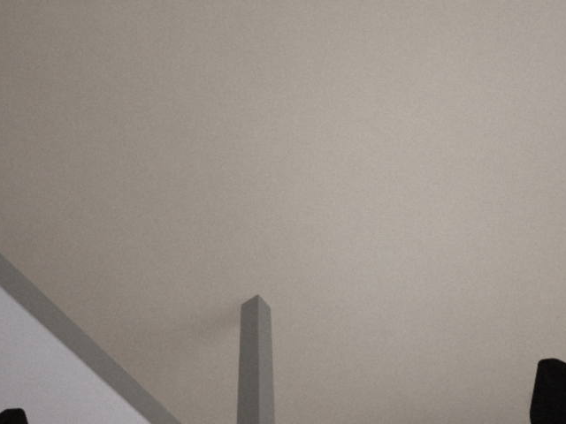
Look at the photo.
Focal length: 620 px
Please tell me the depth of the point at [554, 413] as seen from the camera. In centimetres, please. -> Looks like 10.3 centimetres.
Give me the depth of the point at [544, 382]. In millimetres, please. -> That's 106 millimetres.
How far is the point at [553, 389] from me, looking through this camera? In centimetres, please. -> Roughly 10.2 centimetres from the viewpoint.
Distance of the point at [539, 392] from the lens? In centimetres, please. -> 10.8 centimetres or so.
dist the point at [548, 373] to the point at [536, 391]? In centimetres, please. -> Approximately 0.7 centimetres.
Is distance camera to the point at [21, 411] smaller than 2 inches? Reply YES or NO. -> NO
